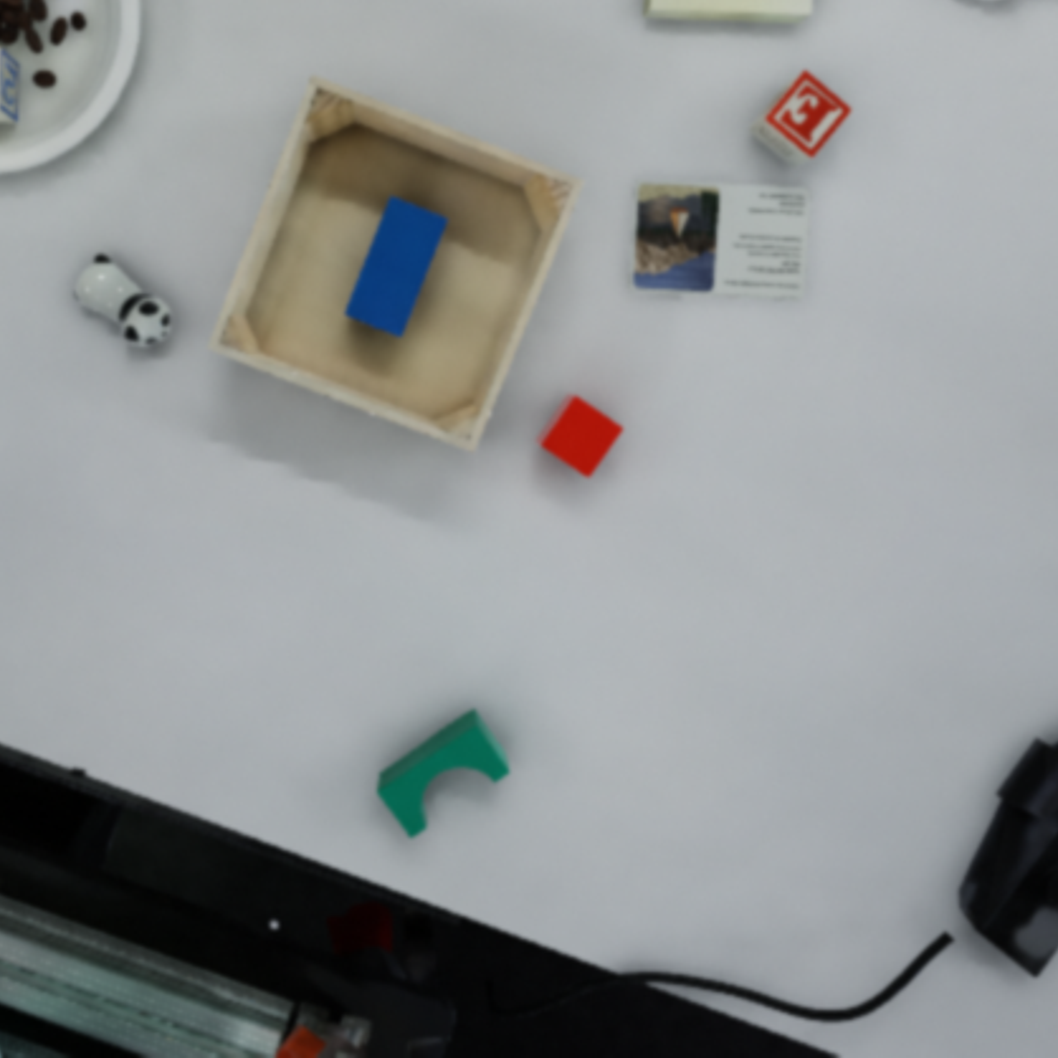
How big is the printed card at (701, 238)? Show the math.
True size ≈ 8.7 cm
Endpoints: (630, 234), (806, 244)
Size in pixels = √((806 − 630)² + (244 − 234)²) = 176 px
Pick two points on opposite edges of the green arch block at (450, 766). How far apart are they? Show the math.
True size ≈ 6.3 cm
Endpoints: (390, 807), (495, 737)
Size in pixels = √((495 − 390)² + (807 − 737)²) = 126 px
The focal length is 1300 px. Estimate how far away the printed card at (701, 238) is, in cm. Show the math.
Depth = focal length × true size ÷ size in pixels = 1300 × 8.7 ÷ 176 = 64.3 cm
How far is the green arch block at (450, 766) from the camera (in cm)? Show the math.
Depth = focal length × true size ÷ size in pixels = 1300 × 6.3 ÷ 126 = 65.0 cm
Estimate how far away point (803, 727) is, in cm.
66.3
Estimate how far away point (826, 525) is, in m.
0.655
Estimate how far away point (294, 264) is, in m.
0.647
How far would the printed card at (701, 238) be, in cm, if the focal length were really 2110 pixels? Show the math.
Depth = focal length × true size ÷ size in pixels = 2110 × 8.7 ÷ 176 = 104.3 cm
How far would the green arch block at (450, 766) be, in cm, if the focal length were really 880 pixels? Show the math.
Depth = focal length × true size ÷ size in pixels = 880 × 6.3 ÷ 126 = 44.0 cm
